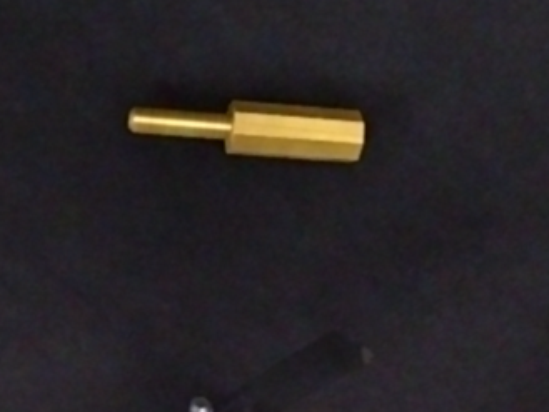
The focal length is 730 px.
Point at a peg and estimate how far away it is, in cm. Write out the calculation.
Pixel: (311, 125)
Endpoints: (128, 118), (363, 137)
Apparent size = √((363 - 128)² + (137 - 118)²) = 236 px
True size ≈ 4.6 cm
Distance from the camera = focal length × true size / apparent size = 730 × 4.6 / 236 = 14.2 cm
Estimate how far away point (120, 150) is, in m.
0.156
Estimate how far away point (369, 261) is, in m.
0.178
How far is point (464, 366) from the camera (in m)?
0.204
